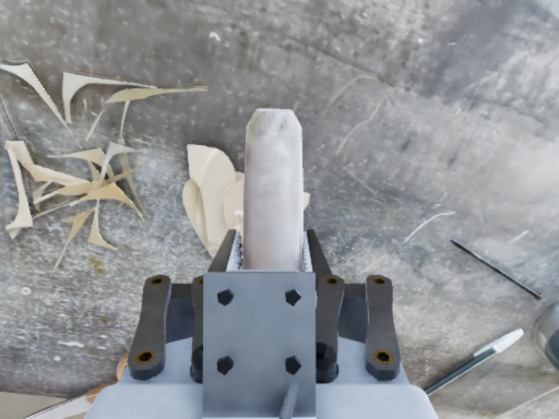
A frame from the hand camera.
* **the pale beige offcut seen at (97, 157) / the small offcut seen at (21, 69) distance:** 68 mm
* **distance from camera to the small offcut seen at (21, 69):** 224 mm
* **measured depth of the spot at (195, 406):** 93 mm
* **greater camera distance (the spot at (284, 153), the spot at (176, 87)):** The spot at (176, 87)
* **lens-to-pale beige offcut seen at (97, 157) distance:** 257 mm
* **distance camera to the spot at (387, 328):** 126 mm
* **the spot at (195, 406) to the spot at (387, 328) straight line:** 68 mm
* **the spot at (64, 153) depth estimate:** 257 mm
